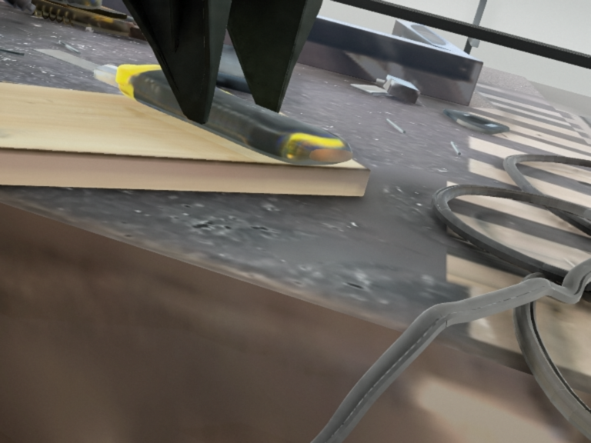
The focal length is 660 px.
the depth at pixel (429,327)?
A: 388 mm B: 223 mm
B
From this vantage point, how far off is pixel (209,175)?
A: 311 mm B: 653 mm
A
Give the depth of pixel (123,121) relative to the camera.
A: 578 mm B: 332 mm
B
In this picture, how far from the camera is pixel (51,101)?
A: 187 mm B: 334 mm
B
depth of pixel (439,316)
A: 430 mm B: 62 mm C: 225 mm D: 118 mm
C
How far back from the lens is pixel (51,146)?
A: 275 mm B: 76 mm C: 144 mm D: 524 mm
A
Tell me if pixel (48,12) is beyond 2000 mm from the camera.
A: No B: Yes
A
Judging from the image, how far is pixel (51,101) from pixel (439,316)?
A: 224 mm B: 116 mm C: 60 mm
A
